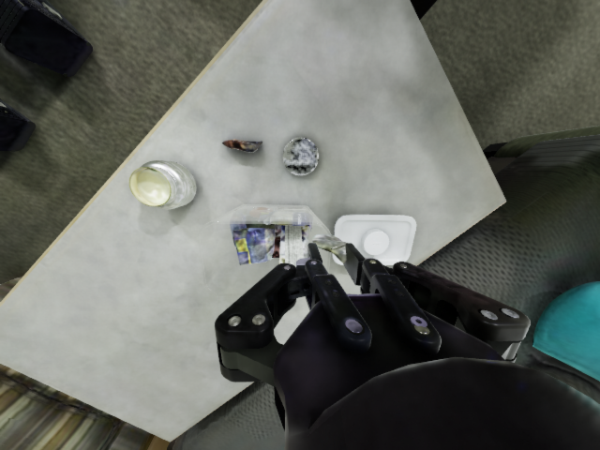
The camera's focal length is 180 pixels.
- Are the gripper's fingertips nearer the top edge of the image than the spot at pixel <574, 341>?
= yes
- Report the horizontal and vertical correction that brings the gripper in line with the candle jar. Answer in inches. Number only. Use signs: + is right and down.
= [-9.4, -2.6]
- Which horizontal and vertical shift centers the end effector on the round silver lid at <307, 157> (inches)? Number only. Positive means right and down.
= [-0.3, -3.9]
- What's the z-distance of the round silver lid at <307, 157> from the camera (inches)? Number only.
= 12.4
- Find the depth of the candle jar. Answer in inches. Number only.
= 11.0
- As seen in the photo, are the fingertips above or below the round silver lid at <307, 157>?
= below
